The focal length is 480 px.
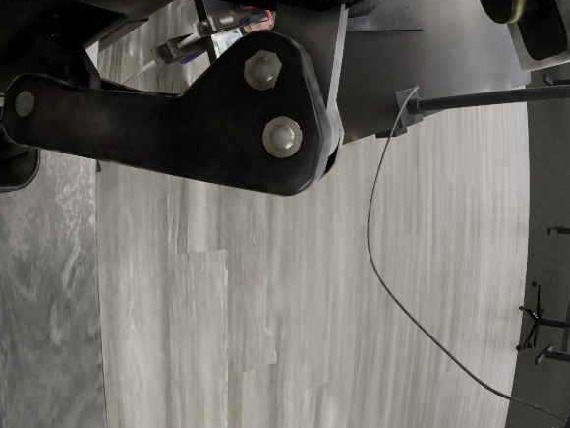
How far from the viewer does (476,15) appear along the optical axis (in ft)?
3.389

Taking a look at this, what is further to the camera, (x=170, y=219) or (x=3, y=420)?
(x=170, y=219)

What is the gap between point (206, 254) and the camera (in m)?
1.527

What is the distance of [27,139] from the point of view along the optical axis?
0.076 m

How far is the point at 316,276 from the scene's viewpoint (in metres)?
1.899

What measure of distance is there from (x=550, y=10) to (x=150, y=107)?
0.121 m

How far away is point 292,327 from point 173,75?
101.8 centimetres

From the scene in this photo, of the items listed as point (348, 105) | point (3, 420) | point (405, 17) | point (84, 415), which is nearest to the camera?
point (3, 420)

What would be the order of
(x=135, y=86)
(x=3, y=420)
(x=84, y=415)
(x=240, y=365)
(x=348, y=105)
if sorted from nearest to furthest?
(x=3, y=420) < (x=84, y=415) < (x=348, y=105) < (x=135, y=86) < (x=240, y=365)

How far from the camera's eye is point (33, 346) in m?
0.356

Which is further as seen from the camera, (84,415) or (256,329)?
(256,329)

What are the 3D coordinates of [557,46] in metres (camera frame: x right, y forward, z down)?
(0.084, 0.125, -0.050)

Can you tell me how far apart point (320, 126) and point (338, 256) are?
1.945 meters

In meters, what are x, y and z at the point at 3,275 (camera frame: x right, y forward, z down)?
(-0.225, 0.339, 0.048)

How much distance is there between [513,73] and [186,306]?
120.0 cm

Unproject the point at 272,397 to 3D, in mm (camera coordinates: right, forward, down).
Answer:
(-35, 1759, 699)

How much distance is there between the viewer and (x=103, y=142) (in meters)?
0.073

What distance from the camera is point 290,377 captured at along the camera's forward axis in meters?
1.821

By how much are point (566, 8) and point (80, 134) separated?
0.431 ft

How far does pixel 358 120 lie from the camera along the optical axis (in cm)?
69.0

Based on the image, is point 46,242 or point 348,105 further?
point 348,105

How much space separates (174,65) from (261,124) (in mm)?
1467

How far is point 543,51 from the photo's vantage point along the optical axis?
13.3 centimetres
